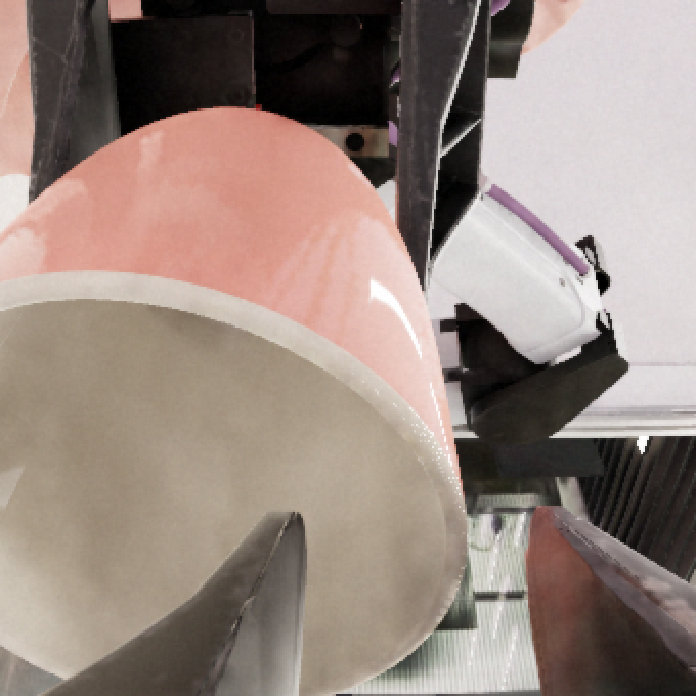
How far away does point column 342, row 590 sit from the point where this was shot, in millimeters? 127
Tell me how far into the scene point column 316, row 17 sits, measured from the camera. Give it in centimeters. 20.6
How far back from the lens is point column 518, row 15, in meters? 0.261
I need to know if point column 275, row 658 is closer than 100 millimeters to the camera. Yes
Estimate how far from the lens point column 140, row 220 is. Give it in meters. 0.085
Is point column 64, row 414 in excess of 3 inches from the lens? Yes
